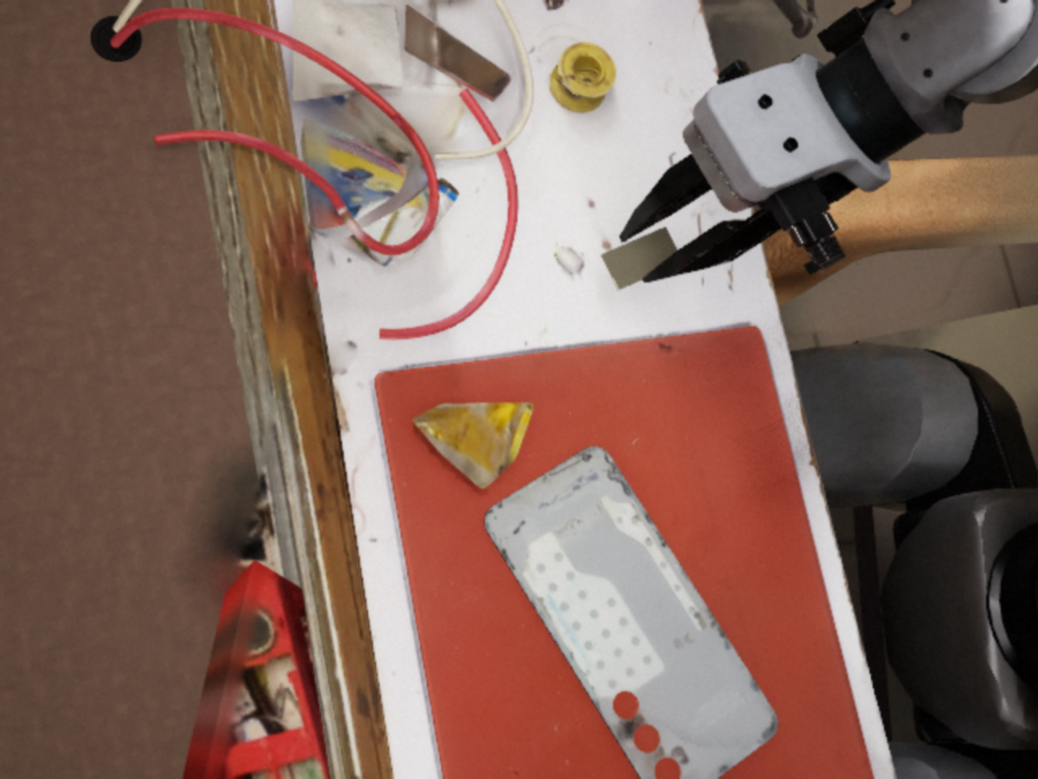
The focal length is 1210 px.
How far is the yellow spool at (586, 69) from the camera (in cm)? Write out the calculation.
Physical size ~ 3.5 cm
Endpoints: (562, 106), (601, 48)
Size in pixels = sqrt((601 - 562)**2 + (106 - 48)**2) = 70 px
Depth = focal length * physical size / size in pixels = 1210 * 3.5 / 70 = 60.5 cm
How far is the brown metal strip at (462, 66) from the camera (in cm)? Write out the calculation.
Physical size ~ 6.0 cm
Endpoints: (405, 27), (501, 92)
Size in pixels = sqrt((501 - 405)**2 + (92 - 27)**2) = 116 px
Depth = focal length * physical size / size in pixels = 1210 * 6.0 / 116 = 62.6 cm
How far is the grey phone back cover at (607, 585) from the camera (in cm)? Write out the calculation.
Physical size ~ 16.1 cm
Endpoints: (540, 477), (724, 773)
Size in pixels = sqrt((724 - 540)**2 + (773 - 477)**2) = 349 px
Depth = focal length * physical size / size in pixels = 1210 * 16.1 / 349 = 55.8 cm
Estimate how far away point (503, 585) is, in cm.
56.6
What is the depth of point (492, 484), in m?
0.577
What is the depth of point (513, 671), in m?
0.556
